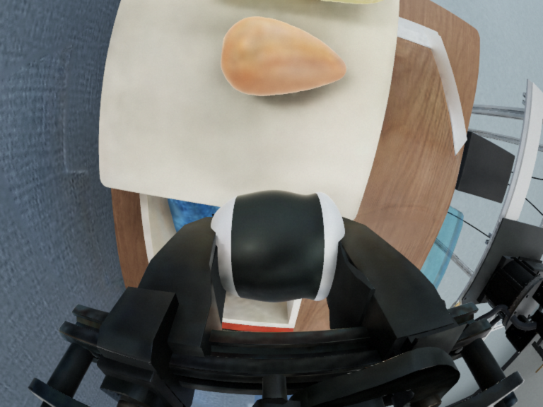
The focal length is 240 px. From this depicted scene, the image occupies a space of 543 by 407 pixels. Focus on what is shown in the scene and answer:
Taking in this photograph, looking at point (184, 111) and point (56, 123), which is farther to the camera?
point (56, 123)

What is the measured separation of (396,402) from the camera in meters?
0.029

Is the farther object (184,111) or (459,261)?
(459,261)

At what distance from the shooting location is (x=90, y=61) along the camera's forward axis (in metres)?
0.144

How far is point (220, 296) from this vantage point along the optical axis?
2.39 inches

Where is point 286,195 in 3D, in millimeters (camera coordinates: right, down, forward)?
(4, -2, 65)

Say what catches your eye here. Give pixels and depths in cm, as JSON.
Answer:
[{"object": "orange carrot", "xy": [259, 53], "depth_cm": 6.6}]

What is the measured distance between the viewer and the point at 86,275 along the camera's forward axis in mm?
191

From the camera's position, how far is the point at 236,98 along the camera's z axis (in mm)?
102

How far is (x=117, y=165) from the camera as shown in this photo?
113mm

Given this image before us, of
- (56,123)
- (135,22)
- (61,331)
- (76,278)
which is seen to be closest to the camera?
(61,331)

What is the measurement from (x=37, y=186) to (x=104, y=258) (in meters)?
0.135

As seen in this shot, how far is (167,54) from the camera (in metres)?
0.093

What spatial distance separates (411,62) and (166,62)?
21.9 centimetres

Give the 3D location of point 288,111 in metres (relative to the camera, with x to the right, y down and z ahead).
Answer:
(0.008, -0.042, 0.104)

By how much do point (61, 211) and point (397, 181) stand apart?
324 mm

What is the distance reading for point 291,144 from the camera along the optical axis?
0.361ft

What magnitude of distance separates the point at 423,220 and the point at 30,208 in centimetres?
37.9
